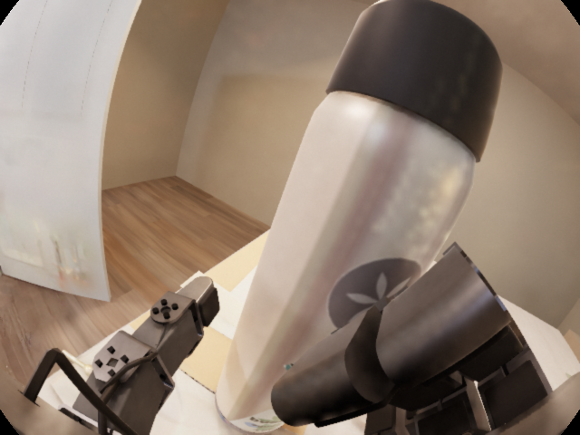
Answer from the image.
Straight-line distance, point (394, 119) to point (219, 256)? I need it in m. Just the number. 1.941
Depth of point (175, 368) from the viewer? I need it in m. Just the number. 0.106
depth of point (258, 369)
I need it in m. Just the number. 0.120
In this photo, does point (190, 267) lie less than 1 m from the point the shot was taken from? Nope.
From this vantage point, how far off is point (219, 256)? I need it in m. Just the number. 1.878
